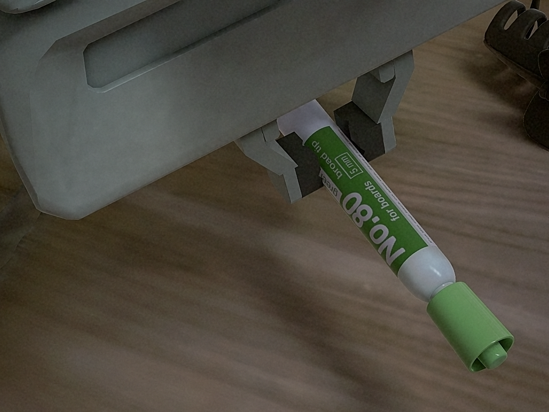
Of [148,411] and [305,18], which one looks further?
[148,411]

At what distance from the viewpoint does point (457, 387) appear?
1.070 ft

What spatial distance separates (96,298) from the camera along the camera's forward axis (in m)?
0.375

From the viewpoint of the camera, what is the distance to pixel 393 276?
36.0 centimetres

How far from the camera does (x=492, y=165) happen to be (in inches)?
15.21

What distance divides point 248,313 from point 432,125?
126 millimetres

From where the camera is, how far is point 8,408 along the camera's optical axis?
0.349 metres

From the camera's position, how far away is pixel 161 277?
376 mm

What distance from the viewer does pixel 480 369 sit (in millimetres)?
275

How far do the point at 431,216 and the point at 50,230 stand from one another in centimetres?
17.2

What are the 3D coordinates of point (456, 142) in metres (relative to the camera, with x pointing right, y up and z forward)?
(0.083, 0.029, 0.397)

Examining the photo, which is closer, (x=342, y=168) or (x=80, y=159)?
(x=80, y=159)

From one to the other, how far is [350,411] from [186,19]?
16.2cm

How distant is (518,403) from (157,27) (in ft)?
0.618

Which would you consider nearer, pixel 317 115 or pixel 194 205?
pixel 317 115

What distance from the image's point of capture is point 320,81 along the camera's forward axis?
0.905 feet

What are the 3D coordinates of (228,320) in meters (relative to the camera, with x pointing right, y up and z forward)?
(-0.019, -0.047, 0.358)
